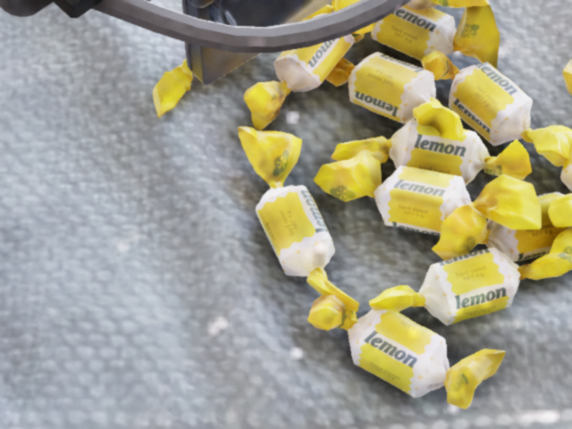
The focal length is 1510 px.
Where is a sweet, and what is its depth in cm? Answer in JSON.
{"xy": [276, 154], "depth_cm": 40.1}
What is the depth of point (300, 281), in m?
0.40
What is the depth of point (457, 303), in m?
0.38
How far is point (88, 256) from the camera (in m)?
0.40
